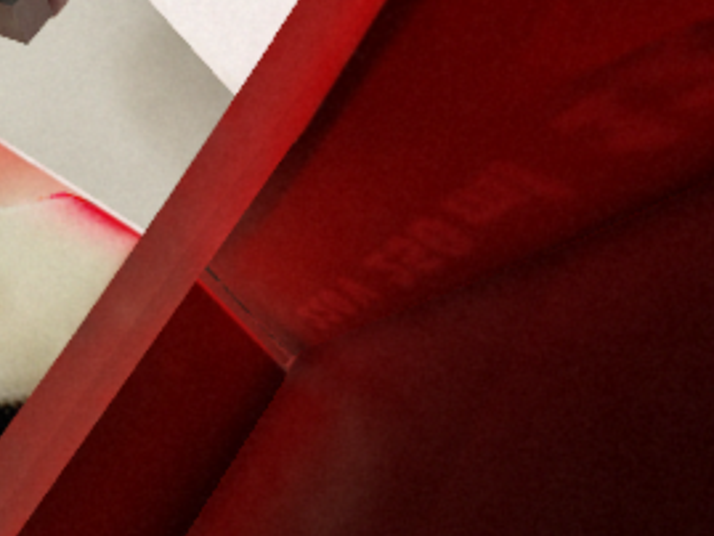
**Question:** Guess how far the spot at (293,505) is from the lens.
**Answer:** Maybe 119mm.

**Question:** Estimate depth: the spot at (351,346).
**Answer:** 150mm.

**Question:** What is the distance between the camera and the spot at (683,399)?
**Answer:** About 74mm from the camera.

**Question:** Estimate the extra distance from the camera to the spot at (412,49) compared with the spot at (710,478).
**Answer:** Approximately 36mm.

